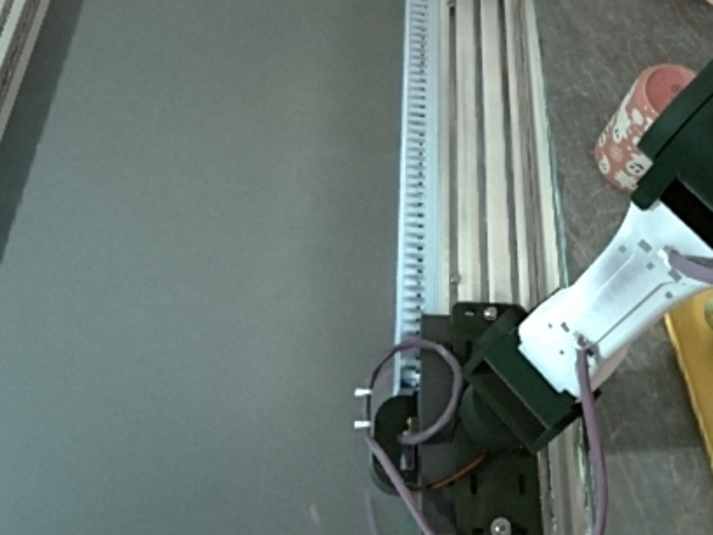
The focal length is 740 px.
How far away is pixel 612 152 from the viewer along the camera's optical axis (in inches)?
28.34

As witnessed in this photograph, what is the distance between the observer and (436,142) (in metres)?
0.754

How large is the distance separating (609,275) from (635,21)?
0.581 meters

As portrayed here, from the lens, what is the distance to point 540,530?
59.5 centimetres

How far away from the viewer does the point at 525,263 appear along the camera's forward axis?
0.709m

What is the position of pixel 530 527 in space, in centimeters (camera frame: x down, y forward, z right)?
(20.2, 59.6, 14.2)

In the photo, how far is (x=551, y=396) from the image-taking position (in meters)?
0.496

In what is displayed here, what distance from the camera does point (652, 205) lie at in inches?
13.20

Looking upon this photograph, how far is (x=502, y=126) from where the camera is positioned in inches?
30.30

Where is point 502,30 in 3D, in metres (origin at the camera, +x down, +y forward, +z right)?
(-0.283, 0.834, 0.176)

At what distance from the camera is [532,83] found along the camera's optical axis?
807 mm

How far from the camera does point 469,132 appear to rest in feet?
2.508

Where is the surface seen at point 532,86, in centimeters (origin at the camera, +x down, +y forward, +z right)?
(-20.8, 80.5, 20.4)
